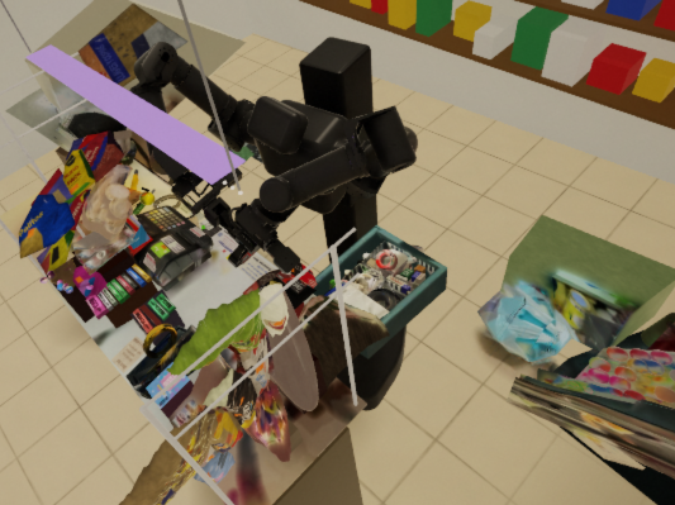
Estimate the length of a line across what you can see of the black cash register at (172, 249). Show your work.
Real span: about 26.9 cm
Endpoints: (136, 214), (193, 270)
Apparent span = sqrt((193 - 136)^2 + (270 - 214)^2) = 80 px
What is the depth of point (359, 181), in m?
1.328
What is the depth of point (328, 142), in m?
1.391
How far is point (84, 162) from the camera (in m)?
1.452
